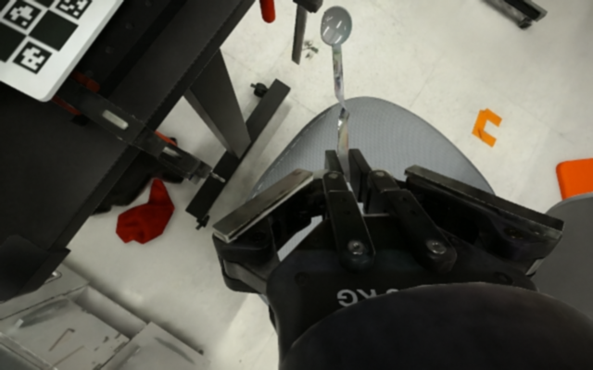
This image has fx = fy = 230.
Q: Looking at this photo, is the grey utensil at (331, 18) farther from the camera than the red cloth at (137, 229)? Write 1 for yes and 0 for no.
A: 0
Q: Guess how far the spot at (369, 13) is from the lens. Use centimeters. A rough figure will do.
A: 111 centimeters
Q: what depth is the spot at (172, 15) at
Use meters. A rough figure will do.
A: 0.20 meters
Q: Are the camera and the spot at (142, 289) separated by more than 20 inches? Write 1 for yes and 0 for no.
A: 1
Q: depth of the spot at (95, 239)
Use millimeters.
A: 890 millimeters
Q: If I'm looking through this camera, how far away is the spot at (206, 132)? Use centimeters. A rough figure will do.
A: 97 centimeters
